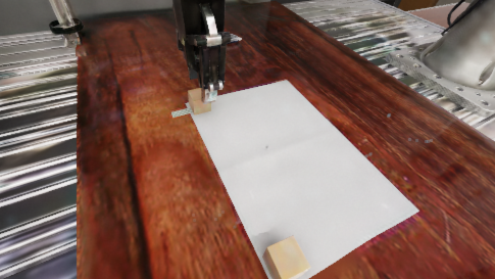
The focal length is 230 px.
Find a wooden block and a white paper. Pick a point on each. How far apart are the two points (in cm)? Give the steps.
Wooden block: pixel (282, 260), depth ≈ 21.2 cm
White paper: pixel (279, 184), depth ≈ 30.1 cm
Difference in the image plane ≈ 4.7 cm
Depth difference = 30.1 − 21.2 = 8.9 cm
Straight-line distance = √(difference in the image plane² + depth difference²) = √(4.7² + 8.9²) = 10.1 cm
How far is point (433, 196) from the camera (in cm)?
30.4
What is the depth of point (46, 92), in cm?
40.0
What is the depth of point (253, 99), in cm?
41.9
